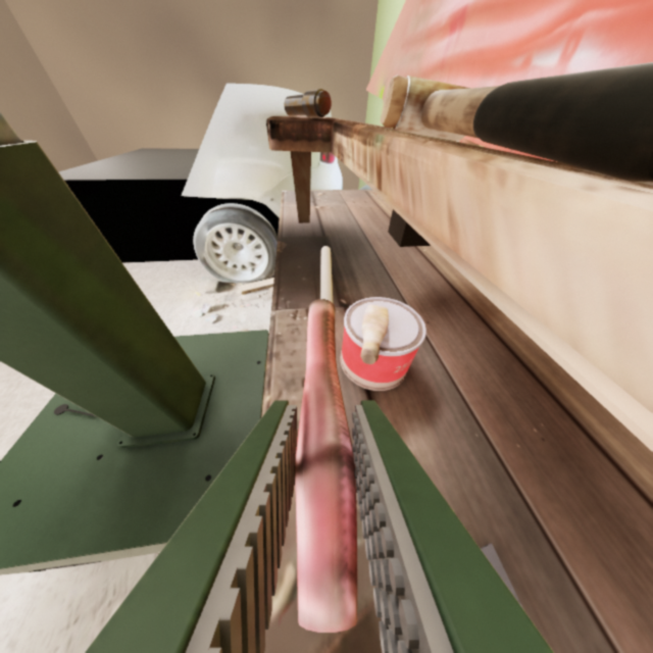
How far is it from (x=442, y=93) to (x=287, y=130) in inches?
10.82

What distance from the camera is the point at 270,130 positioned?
0.390 metres

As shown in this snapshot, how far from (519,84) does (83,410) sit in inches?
37.57

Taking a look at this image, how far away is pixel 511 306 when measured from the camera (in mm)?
89

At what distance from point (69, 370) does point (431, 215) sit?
1.703 ft

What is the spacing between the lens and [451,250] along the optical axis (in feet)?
0.404

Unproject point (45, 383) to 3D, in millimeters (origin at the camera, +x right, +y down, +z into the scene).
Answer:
(-448, 90, 348)

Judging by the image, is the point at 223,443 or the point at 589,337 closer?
the point at 589,337

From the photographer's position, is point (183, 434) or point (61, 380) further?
point (183, 434)

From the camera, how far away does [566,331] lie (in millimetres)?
74

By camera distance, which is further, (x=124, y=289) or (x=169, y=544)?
(x=124, y=289)

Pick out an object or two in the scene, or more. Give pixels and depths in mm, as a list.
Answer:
- pink handled screwdriver [334,514]: 54 mm

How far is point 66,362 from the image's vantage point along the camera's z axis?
32.2 centimetres

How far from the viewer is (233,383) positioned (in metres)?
0.641

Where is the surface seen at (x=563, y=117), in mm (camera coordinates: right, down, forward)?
(110, -97, 102)

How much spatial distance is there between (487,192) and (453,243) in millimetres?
28

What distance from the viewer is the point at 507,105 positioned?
134 mm

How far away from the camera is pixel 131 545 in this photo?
0.402 m
